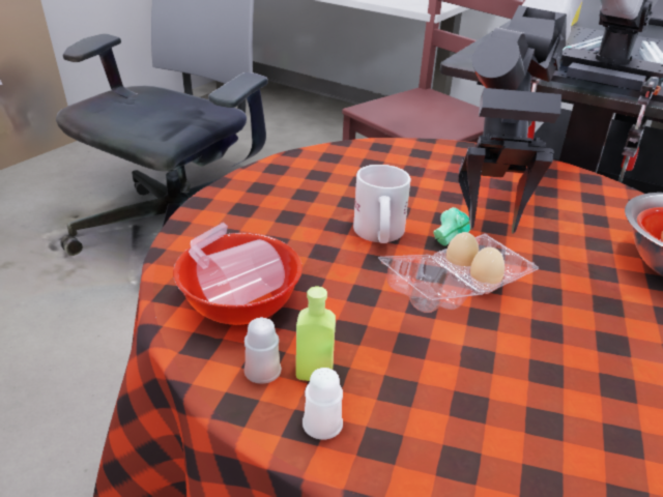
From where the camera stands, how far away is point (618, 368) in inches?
29.81

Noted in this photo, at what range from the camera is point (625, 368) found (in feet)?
2.486

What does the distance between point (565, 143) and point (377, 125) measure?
34.22 inches

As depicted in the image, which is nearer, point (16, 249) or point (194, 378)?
point (194, 378)

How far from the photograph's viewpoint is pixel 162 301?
0.830 metres

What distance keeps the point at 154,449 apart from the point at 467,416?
417 mm

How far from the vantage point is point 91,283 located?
2060mm

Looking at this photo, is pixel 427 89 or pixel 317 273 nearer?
pixel 317 273

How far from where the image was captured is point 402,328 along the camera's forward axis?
2.634ft

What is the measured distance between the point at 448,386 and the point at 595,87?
0.795 meters

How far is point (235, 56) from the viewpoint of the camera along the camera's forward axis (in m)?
2.071

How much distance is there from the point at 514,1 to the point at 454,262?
1463mm

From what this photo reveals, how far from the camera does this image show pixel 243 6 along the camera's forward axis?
1976 mm

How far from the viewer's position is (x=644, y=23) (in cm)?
117.1

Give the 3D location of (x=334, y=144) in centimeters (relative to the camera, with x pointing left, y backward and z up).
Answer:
(-0.5, -127.5, 21.2)

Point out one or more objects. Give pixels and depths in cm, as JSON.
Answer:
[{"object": "white shaker", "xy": [323, 396], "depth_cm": 62.2}, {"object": "clear egg carton", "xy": [421, 281], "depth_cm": 88.5}, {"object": "white mug", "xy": [387, 195], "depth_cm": 92.2}, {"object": "green bottle", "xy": [318, 350], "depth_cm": 69.0}]

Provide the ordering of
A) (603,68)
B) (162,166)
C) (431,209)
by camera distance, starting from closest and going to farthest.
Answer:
(431,209)
(603,68)
(162,166)

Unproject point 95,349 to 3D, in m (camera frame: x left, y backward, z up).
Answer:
(0.679, -1.801, -0.291)
